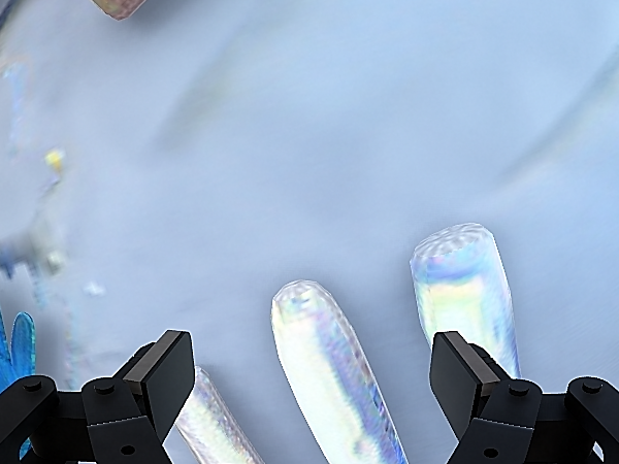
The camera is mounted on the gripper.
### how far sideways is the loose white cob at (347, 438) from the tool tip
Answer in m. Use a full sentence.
With respect to the gripper tips, the lateral displacement of the loose white cob at (347, 438) is 0.018 meters to the right.

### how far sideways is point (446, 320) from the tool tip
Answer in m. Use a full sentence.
With respect to the gripper tips, the lateral displacement of point (446, 320) is 0.064 meters to the right.

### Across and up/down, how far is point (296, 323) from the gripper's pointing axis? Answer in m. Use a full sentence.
The gripper should go 0.008 meters to the left and 0.012 meters down.

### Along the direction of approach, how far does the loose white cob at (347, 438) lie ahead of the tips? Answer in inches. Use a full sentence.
Along where the gripper points, the separation between its tips and the loose white cob at (347, 438) is 2.0 inches.

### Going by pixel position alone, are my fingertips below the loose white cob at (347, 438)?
No.

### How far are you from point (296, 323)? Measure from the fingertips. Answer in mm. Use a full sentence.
The Euclidean distance from the gripper fingertips to point (296, 323) is 61 millimeters.

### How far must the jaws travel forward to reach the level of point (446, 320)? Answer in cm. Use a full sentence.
The approach-axis offset between the TCP and point (446, 320) is 5.1 centimeters.

